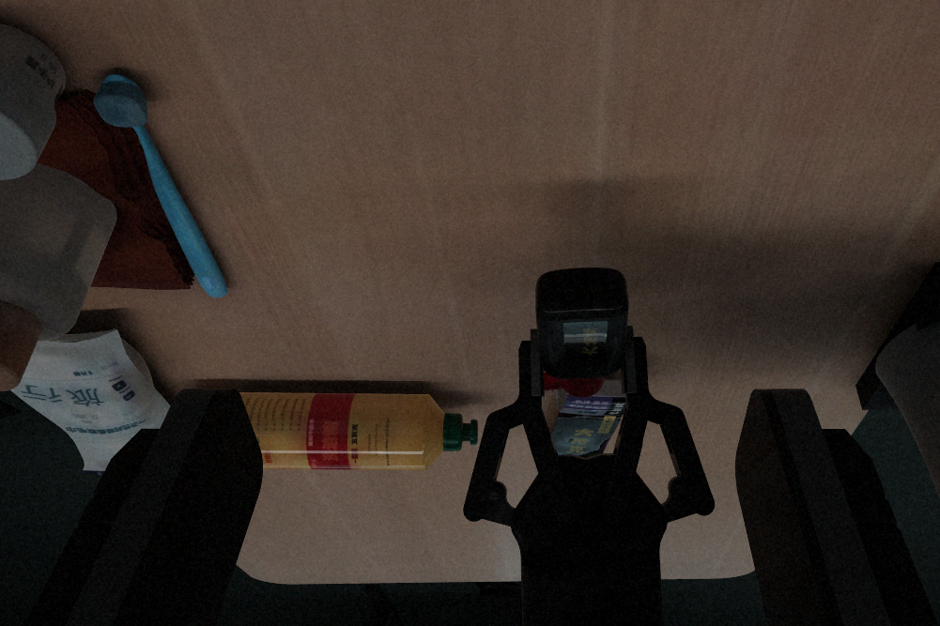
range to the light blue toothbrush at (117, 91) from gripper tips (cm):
32.6
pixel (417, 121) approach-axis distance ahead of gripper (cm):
27.6
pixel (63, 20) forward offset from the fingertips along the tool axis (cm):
25.9
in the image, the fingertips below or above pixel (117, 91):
below
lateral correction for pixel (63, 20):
left
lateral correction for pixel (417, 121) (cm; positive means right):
-5.7
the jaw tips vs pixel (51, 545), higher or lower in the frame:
higher
